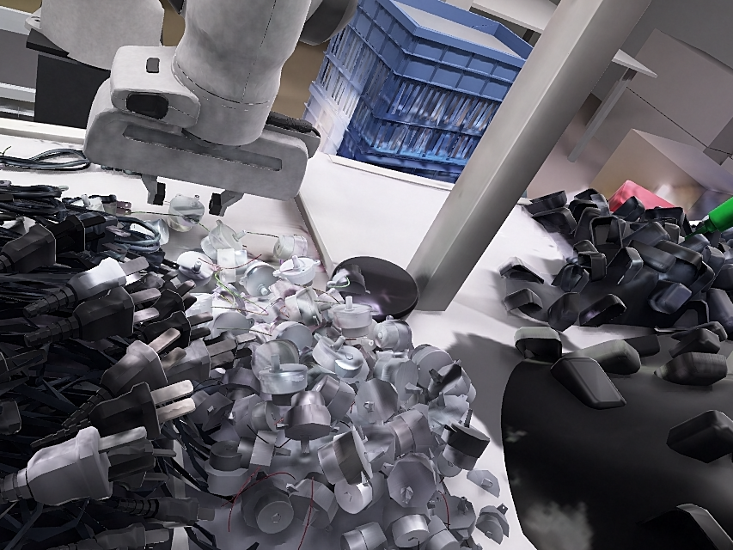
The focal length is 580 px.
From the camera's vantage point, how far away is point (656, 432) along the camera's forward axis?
0.56m

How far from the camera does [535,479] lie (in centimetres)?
50.9

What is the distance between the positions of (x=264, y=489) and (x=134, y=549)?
9.7 cm

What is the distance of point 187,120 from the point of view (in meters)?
0.48

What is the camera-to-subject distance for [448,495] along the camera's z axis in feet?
1.50

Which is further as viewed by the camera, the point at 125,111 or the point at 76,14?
the point at 76,14

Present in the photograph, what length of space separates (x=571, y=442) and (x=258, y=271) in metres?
0.34

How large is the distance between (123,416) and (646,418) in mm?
532

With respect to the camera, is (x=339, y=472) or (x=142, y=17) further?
(x=142, y=17)

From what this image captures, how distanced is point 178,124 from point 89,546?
328 mm

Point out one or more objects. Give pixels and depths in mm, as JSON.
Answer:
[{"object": "black cases", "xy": [608, 275], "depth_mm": 860}, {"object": "white motor", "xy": [181, 204], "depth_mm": 598}]

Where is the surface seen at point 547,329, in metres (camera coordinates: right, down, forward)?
(0.206, 0.062, 0.651)

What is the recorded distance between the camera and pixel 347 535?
37.7 cm

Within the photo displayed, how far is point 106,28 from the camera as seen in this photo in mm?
779

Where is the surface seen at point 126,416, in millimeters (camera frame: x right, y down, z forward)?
(-91, 54, 222)

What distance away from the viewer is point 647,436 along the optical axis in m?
0.56

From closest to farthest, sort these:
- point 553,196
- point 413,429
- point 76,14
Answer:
point 413,429, point 76,14, point 553,196

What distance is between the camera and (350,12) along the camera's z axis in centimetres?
54.2
